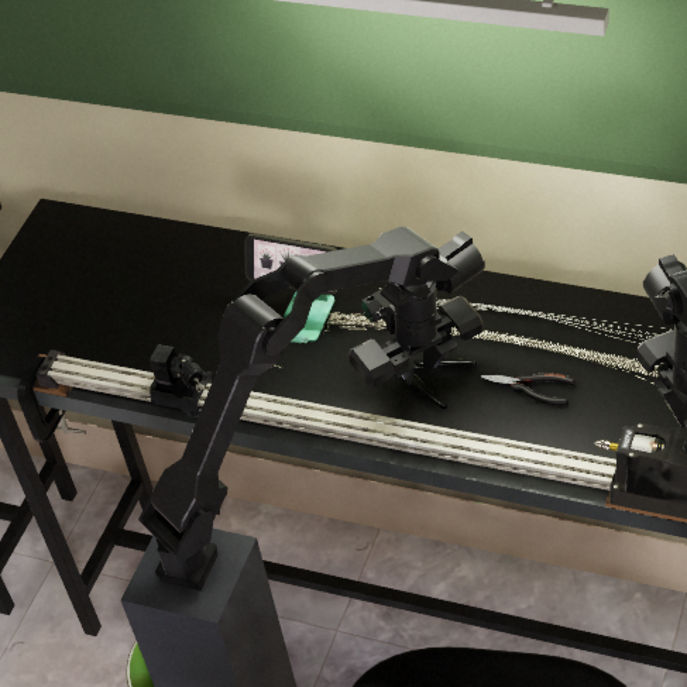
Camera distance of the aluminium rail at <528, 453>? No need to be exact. About 2.2 m from the camera.
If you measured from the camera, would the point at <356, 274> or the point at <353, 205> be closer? The point at <356, 274> is in front.
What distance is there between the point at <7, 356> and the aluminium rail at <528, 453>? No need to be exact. Just about 0.8 m.
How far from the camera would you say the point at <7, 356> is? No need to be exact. Maybe 2.5 m.
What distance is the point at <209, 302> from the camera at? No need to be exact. Approximately 2.5 m.
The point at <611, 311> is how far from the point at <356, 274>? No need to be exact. About 0.5 m apart.
